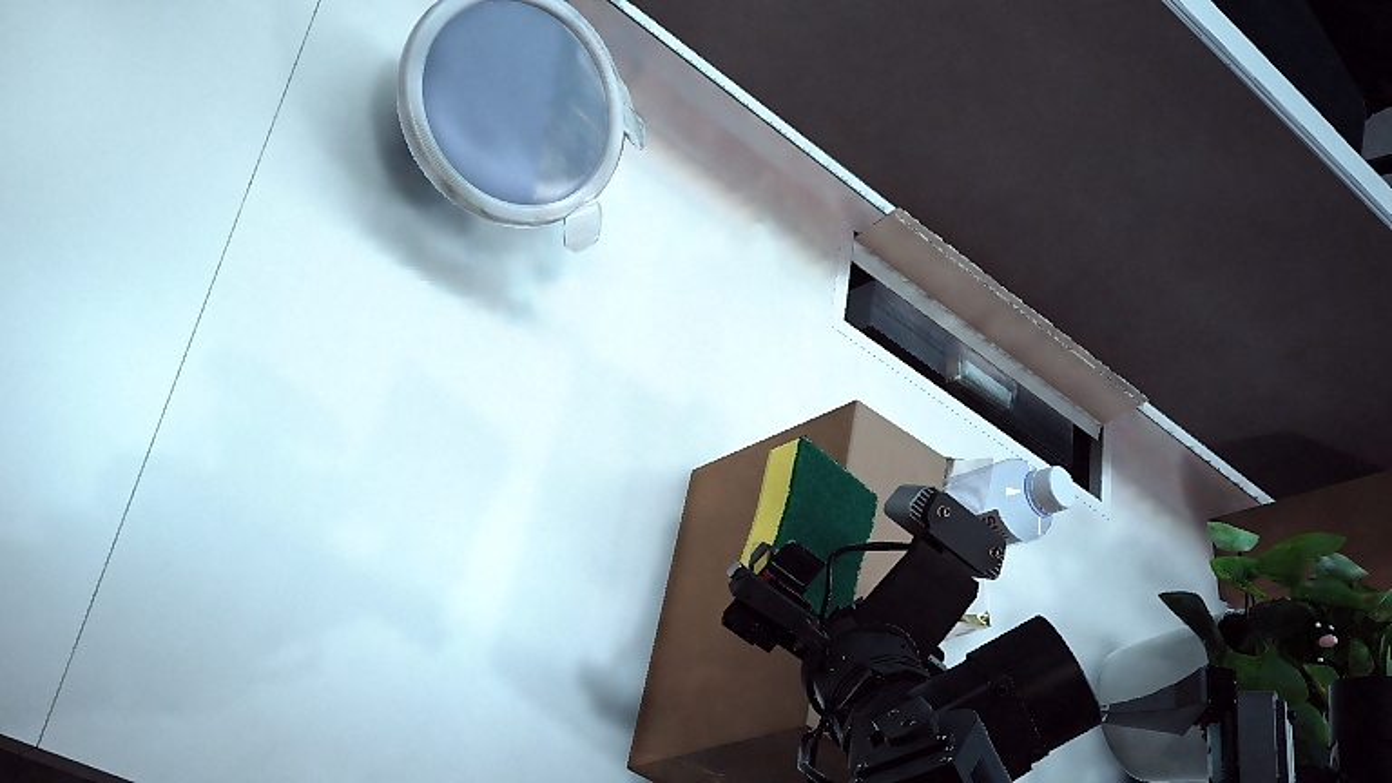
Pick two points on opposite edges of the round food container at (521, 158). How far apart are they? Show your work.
Real span ≈ 16.4 cm
Edge pixels: (402, 49), (619, 158)
Span in pixels = sqrt((619 - 402)^2 + (158 - 49)^2) = 243 px
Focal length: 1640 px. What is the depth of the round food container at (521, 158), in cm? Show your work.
Distance = focal length * real span / span in pixels = 1640 * 16.4 / 243 = 110.7 cm
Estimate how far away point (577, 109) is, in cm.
110.4
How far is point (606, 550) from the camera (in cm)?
113.0
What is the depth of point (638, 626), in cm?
113.0
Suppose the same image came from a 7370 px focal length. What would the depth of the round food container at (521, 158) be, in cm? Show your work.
Distance = focal length * real span / span in pixels = 7370 * 16.4 / 243 = 497.4 cm
